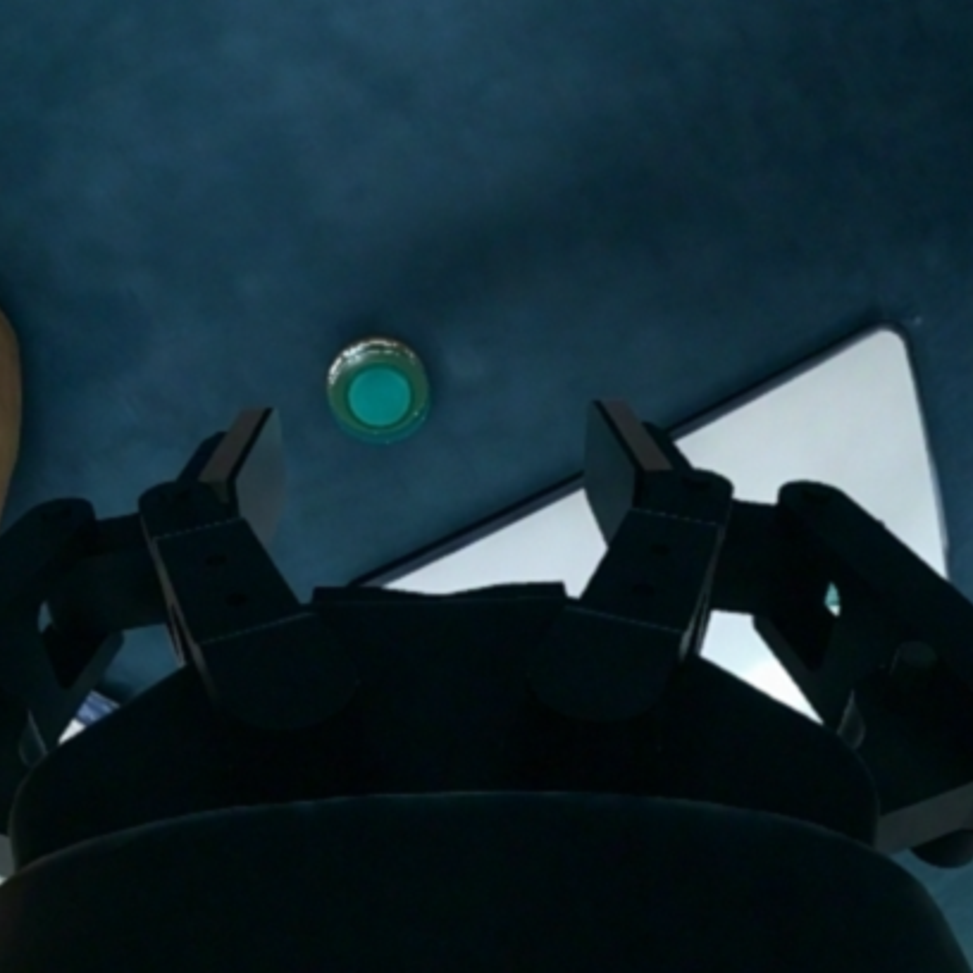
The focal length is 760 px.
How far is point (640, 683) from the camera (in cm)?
6.0
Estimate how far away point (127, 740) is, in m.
0.066
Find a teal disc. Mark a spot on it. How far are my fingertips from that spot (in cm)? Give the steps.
Where the fingertips would meet: pixel (434, 449), depth: about 15.7 cm
Teal disc: pixel (366, 397), depth: about 22.5 cm
Forward = object depth - fingertip depth = 22.5 - 15.7 = 6.8 cm
Right of the fingertips: about -1.9 cm
Down from the fingertips: about -1.4 cm
Straight-line distance = sqrt(forward^2 + right^2 + down^2) = sqrt(6.8^2 + (-1.9)^2 + (-1.4)^2) = 7.2 cm
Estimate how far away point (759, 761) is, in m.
0.060
